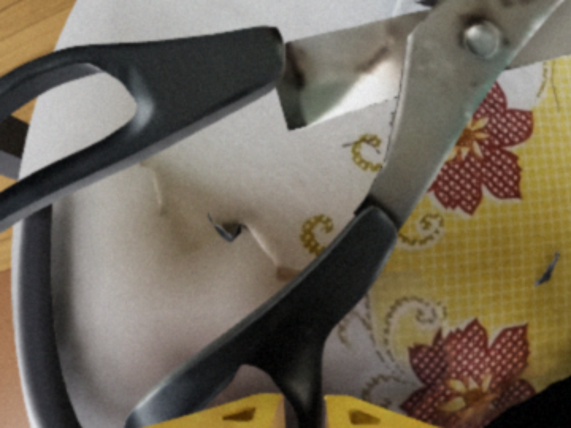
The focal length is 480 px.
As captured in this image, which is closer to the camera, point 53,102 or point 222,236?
point 222,236

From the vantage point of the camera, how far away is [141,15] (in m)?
0.251

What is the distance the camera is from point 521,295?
196mm

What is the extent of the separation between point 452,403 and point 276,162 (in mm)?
137

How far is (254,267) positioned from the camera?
8.56 inches

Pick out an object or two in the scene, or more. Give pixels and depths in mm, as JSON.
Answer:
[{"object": "black handled scissors", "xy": [481, 35], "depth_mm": 78}]

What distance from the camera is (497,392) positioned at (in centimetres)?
19.1

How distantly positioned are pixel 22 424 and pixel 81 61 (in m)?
0.627

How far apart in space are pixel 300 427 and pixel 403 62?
7.0 centimetres

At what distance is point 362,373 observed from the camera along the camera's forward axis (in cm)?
20.2

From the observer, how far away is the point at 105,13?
0.256m

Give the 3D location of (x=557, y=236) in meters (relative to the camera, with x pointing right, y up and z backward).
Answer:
(0.125, -0.010, -0.196)

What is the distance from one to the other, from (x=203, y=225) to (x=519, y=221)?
14.6cm

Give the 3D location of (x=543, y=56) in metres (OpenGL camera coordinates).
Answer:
(0.049, 0.031, -0.080)

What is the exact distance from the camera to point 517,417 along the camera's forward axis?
0.166 metres

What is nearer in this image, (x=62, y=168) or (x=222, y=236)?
(x=62, y=168)

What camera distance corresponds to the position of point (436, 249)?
0.205m

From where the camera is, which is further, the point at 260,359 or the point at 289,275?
the point at 289,275
